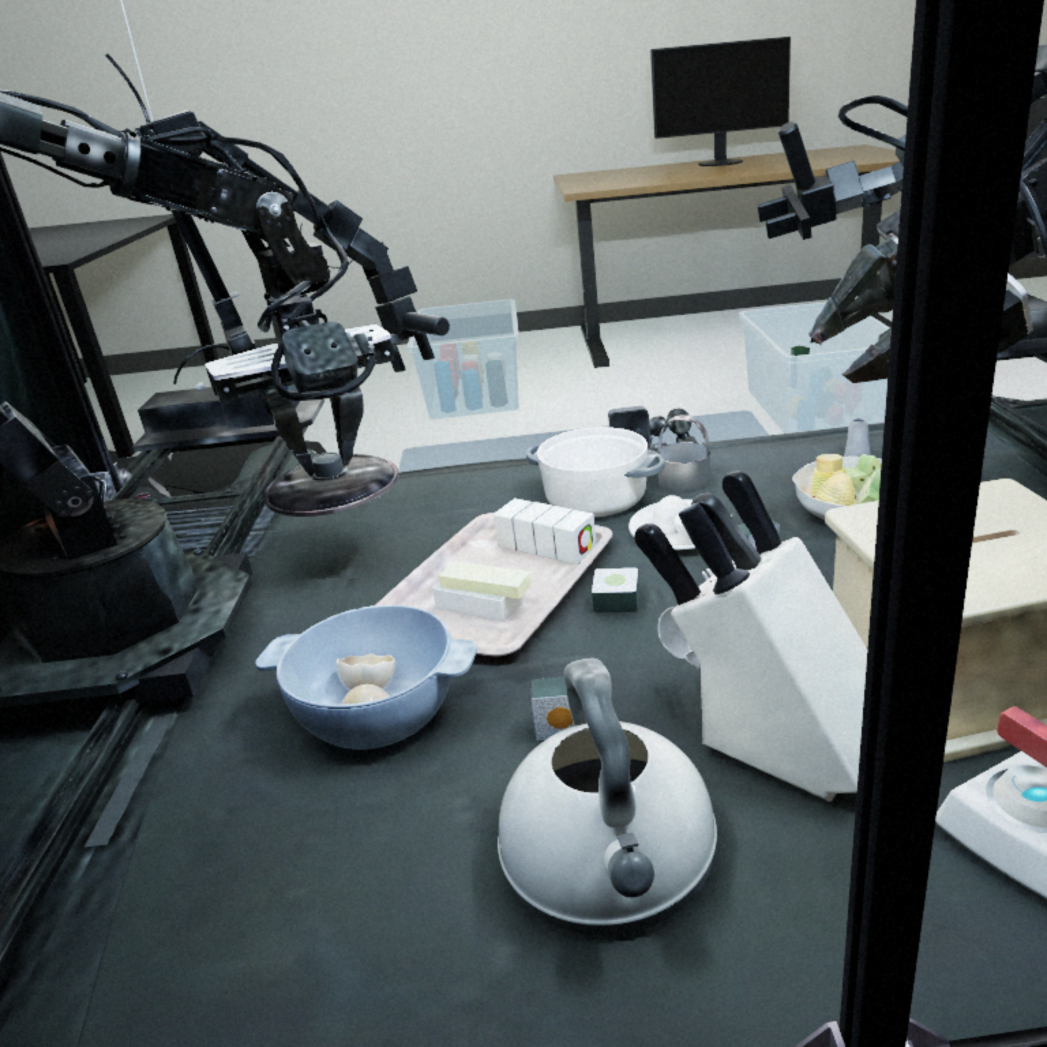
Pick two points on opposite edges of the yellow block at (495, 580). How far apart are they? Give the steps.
Actual span ≈ 7.8 cm
Opposite edges: (440, 573), (530, 586)
Span in the image = sqrt((530 - 440)^2 + (586 - 573)^2) = 91 px
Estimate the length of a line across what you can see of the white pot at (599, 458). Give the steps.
Actual span ≈ 11.6 cm
Opposite edges: (545, 493), (647, 447)
Span in the image = sqrt((647 - 545)^2 + (493 - 447)^2) = 112 px
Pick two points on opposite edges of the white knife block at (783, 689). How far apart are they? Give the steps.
Actual span ≈ 14.2 cm
Opposite edges: (753, 568), (809, 793)
Span in the image = sqrt((809 - 753)^2 + (793 - 568)^2) = 232 px
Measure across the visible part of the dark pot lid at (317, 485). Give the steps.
Actual span ≈ 12.1 cm
Opposite edges: (264, 499), (396, 466)
Span in the image = sqrt((396 - 264)^2 + (499 - 466)^2) = 136 px
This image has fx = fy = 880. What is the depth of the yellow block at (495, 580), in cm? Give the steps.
Depth = focal length * actual span / span in the image = 880 * 7.8 / 91 = 75.4 cm
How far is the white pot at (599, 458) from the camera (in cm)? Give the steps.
Depth = focal length * actual span / span in the image = 880 * 11.6 / 112 = 91.1 cm
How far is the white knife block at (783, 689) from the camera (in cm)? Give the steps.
Depth = focal length * actual span / span in the image = 880 * 14.2 / 232 = 53.9 cm
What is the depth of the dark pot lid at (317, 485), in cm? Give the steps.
Depth = focal length * actual span / span in the image = 880 * 12.1 / 136 = 78.3 cm
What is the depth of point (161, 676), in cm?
64.3
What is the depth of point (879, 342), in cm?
62.9
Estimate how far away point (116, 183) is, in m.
0.62
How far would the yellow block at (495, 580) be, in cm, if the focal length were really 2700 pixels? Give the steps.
Depth = focal length * actual span / span in the image = 2700 * 7.8 / 91 = 231.4 cm
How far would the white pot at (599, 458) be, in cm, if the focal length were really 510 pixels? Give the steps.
Depth = focal length * actual span / span in the image = 510 * 11.6 / 112 = 52.8 cm
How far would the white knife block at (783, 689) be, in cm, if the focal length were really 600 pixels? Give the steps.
Depth = focal length * actual span / span in the image = 600 * 14.2 / 232 = 36.7 cm
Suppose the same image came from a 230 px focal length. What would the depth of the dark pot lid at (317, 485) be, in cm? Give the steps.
Depth = focal length * actual span / span in the image = 230 * 12.1 / 136 = 20.5 cm
